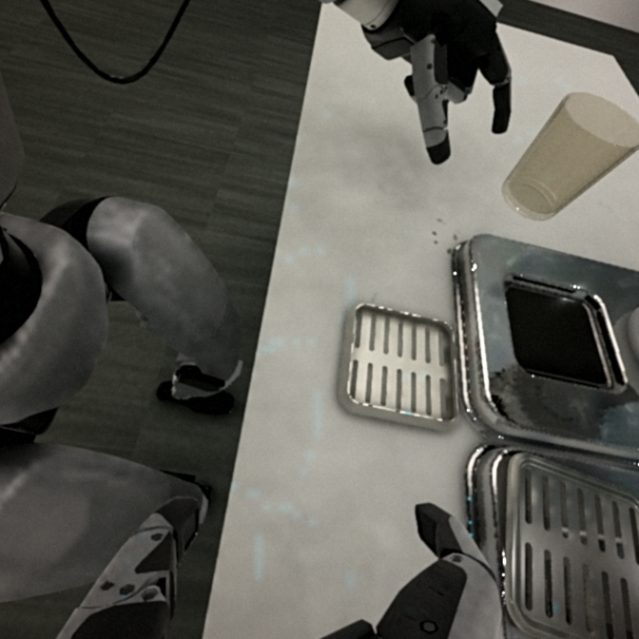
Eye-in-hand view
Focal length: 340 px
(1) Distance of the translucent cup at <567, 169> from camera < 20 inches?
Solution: Yep.
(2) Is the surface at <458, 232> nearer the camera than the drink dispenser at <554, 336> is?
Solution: Nope.
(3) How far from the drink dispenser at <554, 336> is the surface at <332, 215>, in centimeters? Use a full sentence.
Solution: The segment joining the surface at <332, 215> and the drink dispenser at <554, 336> has a length of 24.2 centimeters.
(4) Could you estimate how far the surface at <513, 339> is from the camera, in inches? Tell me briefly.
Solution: The surface at <513, 339> sits 12.2 inches from the camera.
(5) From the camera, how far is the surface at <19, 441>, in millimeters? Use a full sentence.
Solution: Measured from the camera, the surface at <19, 441> is 231 millimeters away.
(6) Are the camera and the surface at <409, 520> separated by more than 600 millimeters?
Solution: Nope.
